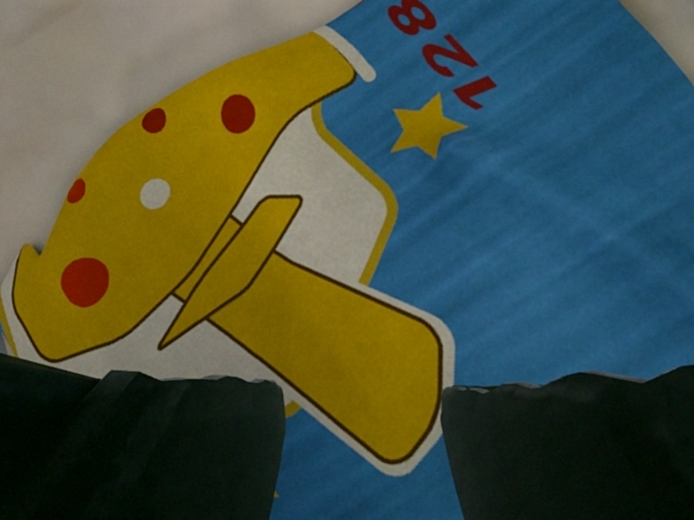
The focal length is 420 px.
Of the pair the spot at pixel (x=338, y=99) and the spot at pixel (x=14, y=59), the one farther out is the spot at pixel (x=14, y=59).
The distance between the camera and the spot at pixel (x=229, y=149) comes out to 184 millimetres.
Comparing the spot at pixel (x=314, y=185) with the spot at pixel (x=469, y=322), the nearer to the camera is the spot at pixel (x=469, y=322).
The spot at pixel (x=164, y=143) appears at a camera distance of 190 millimetres.
